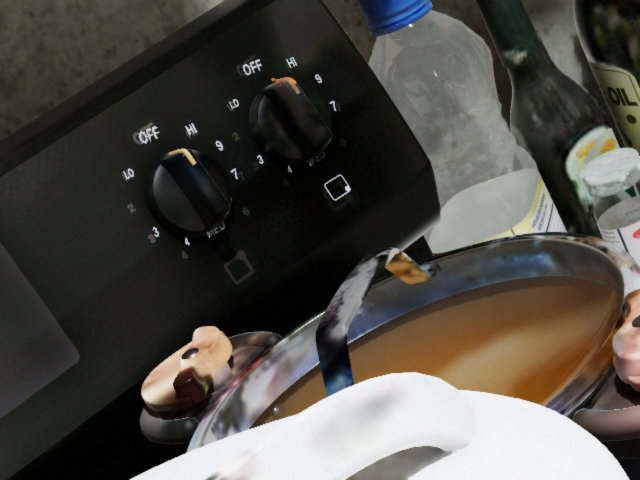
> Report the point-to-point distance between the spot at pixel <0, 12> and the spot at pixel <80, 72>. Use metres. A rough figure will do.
0.06
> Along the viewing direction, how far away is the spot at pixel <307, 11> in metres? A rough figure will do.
0.98
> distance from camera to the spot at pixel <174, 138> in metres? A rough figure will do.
0.93
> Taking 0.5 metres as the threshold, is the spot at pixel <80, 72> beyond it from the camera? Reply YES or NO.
YES
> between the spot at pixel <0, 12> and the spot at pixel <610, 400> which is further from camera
spot at pixel <0, 12>
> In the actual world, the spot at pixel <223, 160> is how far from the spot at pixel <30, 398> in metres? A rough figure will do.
0.17
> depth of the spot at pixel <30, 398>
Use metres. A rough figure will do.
0.86
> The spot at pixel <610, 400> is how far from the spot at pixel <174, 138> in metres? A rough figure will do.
0.35
